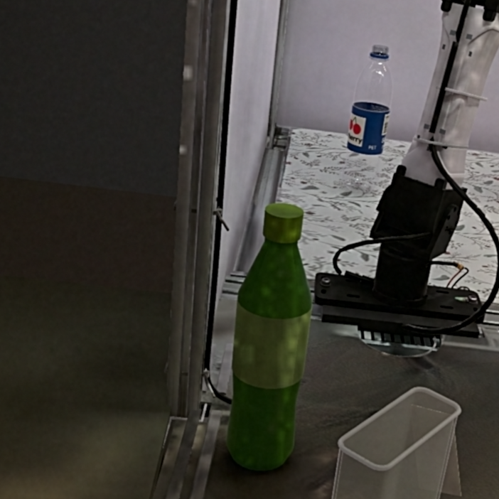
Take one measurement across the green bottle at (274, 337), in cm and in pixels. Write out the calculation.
True size ≈ 5.9 cm
Edge pixels: (234, 332), (307, 341)
Size in pixels = √((307 − 234)² + (341 − 332)²) = 74 px
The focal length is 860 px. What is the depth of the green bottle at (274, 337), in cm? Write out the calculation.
Depth = focal length × true size / size in pixels = 860 × 5.9 / 74 = 68.6 cm
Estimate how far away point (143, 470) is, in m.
0.705
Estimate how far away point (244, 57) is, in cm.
96.9
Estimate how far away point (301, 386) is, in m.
0.854
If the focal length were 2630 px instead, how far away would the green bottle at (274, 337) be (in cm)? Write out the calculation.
Depth = focal length × true size / size in pixels = 2630 × 5.9 / 74 = 209.7 cm
